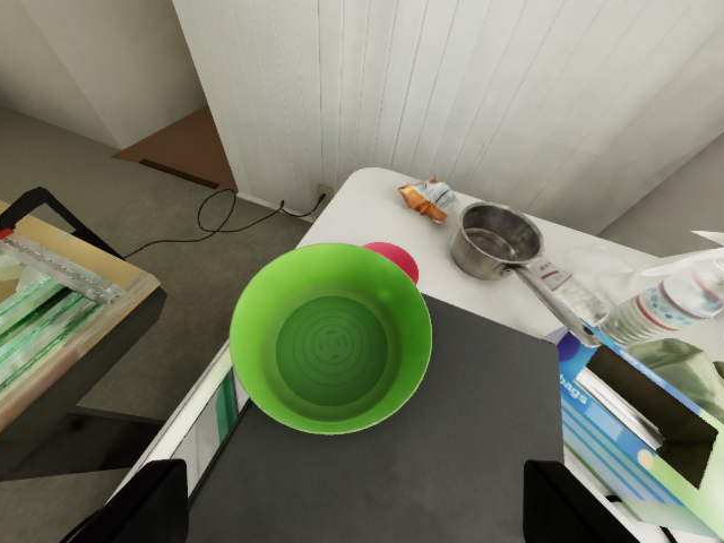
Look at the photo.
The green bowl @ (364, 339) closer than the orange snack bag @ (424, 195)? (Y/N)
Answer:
Y
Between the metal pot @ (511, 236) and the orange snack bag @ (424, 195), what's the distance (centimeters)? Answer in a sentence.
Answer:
Measured in 3D, the distance from the metal pot @ (511, 236) to the orange snack bag @ (424, 195) is 19.8 centimeters.
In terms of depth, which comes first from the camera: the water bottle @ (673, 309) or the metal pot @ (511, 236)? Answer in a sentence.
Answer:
In this photo, of the water bottle @ (673, 309) and the metal pot @ (511, 236), the one closer to the camera is the water bottle.
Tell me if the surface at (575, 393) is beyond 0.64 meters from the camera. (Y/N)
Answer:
N
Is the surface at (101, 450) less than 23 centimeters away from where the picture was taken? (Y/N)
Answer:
N
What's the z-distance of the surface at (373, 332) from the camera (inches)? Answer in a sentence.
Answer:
The surface at (373, 332) appears at a camera distance of 8.0 inches.
